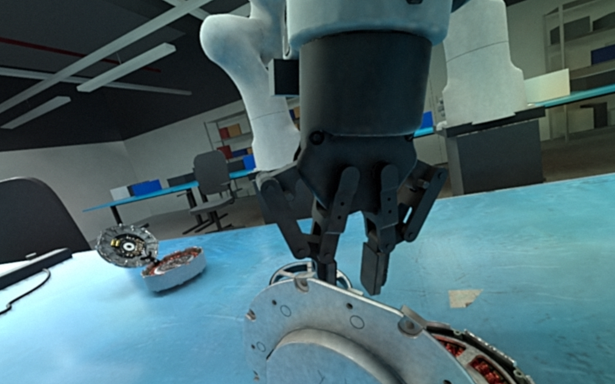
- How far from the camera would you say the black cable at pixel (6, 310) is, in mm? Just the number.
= 495
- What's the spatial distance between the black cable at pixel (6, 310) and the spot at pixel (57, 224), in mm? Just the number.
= 981
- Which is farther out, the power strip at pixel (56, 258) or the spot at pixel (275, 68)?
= power strip at pixel (56, 258)
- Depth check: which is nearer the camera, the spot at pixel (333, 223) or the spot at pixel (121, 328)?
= spot at pixel (333, 223)
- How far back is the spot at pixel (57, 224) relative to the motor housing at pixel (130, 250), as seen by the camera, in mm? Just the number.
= 796
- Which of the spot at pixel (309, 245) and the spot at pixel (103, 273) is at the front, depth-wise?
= spot at pixel (309, 245)
